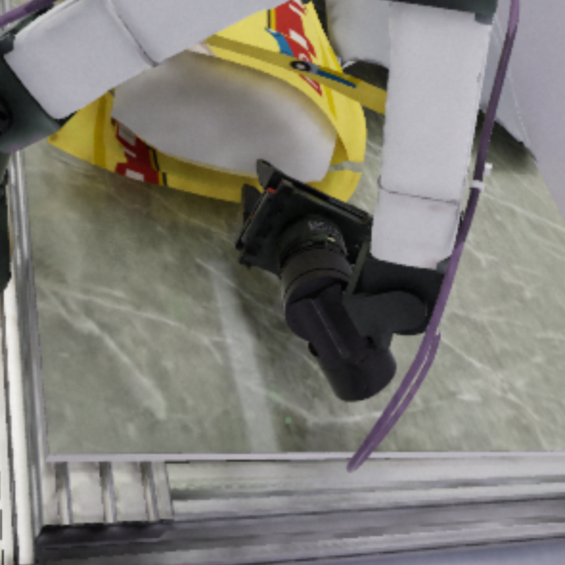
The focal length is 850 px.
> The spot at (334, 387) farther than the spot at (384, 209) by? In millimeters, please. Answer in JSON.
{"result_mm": 121}
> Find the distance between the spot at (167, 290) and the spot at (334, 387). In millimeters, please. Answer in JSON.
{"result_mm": 166}
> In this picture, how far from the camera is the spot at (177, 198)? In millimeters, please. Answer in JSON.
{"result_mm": 797}
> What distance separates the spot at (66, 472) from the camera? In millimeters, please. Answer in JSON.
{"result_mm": 605}
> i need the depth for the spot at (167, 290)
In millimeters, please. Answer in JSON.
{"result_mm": 723}
